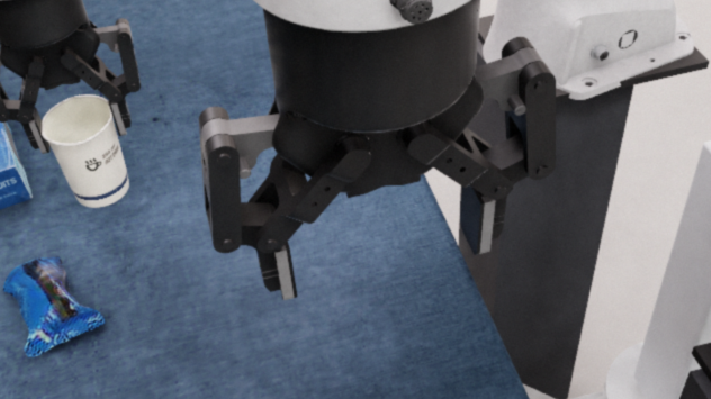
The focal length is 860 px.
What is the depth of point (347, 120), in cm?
29.6
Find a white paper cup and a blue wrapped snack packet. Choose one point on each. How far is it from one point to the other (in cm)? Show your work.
White paper cup: pixel (70, 136), depth ~ 82.0 cm
Blue wrapped snack packet: pixel (50, 295), depth ~ 79.2 cm
Gap in the image plane ~ 14.9 cm
Depth gap = 82.0 - 79.2 = 2.8 cm
Distance = sqrt(gap in the image plane**2 + depth gap**2) = sqrt(14.9**2 + 2.8**2) = 15.2 cm
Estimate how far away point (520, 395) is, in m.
0.685
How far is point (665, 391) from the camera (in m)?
1.008
